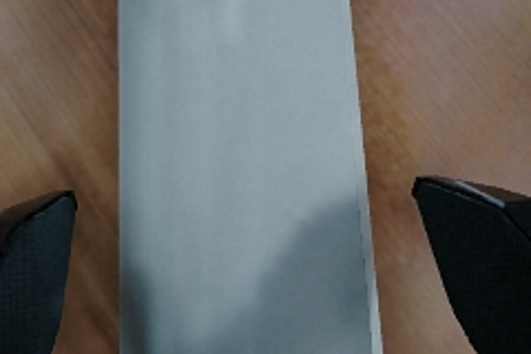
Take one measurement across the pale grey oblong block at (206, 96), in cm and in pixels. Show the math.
True size ≈ 6.2 cm
Edges: (119, 97), (358, 96)
Apparent size = √((358 − 119)² + (97 − 96)²) = 239 px
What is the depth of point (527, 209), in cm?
7.4
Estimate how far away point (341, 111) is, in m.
0.105
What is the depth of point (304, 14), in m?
0.105
